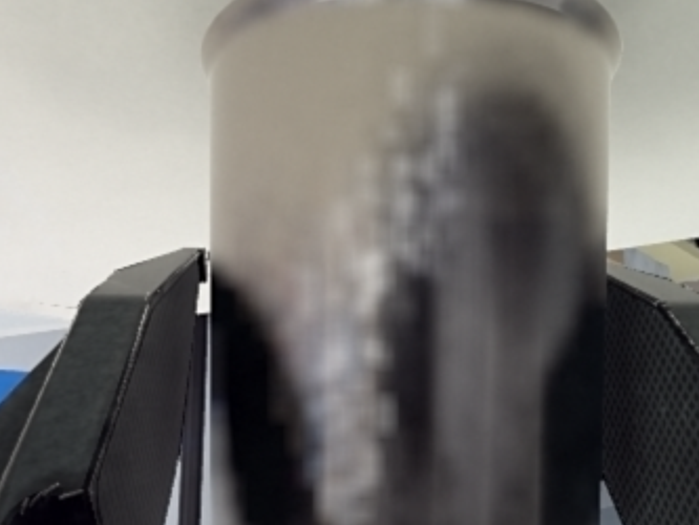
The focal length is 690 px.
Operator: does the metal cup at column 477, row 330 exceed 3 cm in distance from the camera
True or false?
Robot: true
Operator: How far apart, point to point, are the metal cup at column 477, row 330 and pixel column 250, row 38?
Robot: 4.3 cm
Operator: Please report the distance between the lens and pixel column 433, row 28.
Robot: 7.4 cm
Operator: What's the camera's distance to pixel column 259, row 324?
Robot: 7.6 cm
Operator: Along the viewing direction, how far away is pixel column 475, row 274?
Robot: 7.1 cm
